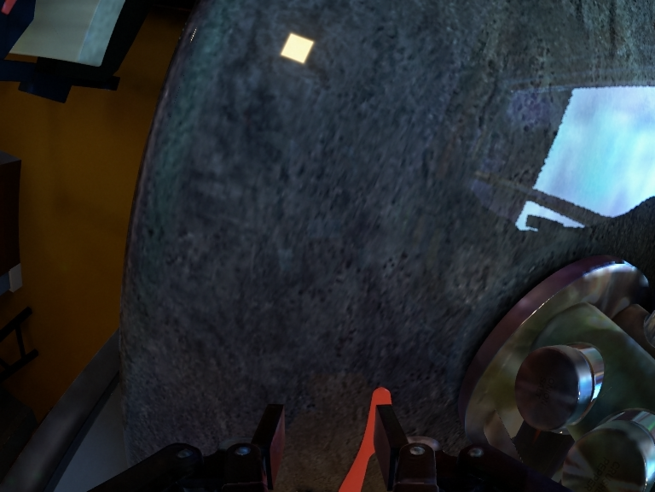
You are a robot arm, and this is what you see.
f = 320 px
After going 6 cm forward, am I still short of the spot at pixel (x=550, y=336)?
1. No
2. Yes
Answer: 1
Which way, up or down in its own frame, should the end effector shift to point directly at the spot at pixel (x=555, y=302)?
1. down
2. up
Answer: 2
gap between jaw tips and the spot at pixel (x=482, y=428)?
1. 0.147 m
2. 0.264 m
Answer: 1
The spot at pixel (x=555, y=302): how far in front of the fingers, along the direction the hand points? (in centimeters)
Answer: 2.7 cm.
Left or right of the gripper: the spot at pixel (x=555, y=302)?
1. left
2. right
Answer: 2
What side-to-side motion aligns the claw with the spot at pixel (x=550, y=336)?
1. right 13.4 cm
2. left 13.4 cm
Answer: 1
